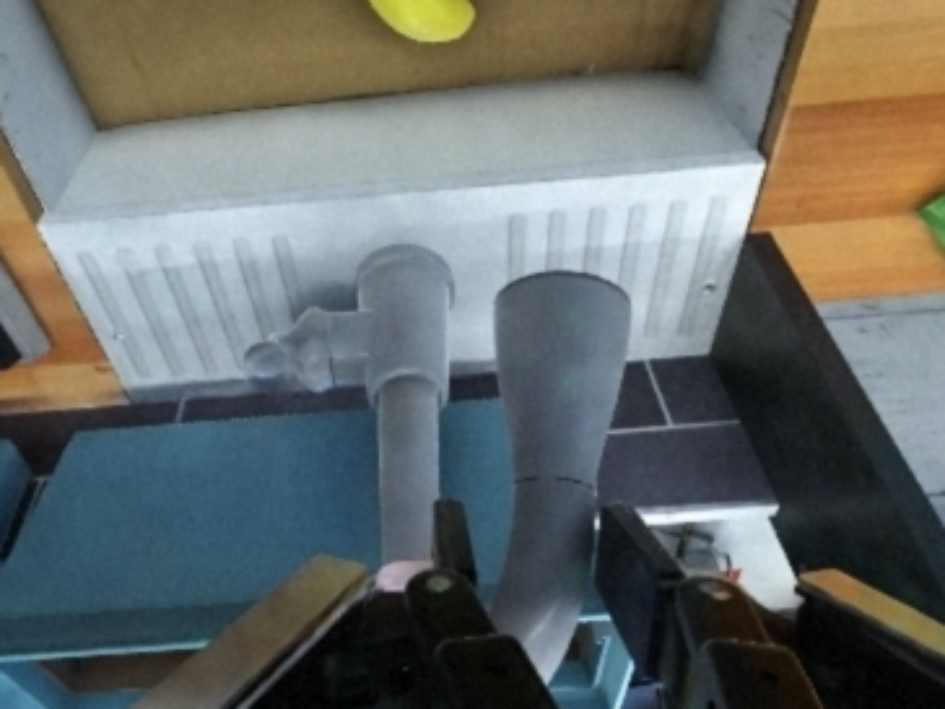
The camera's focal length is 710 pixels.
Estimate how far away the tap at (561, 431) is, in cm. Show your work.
Actual size ≈ 9.6 cm
Edges: (557, 669), (564, 270)
Size in the image = √((564 − 557)² + (669 − 270)²) = 399 px
Distance from the camera = focal length × actual size / size in the image = 710 × 9.6 / 399 = 17.1 cm
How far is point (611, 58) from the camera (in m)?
0.379
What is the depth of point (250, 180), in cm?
33.7
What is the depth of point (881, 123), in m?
0.298
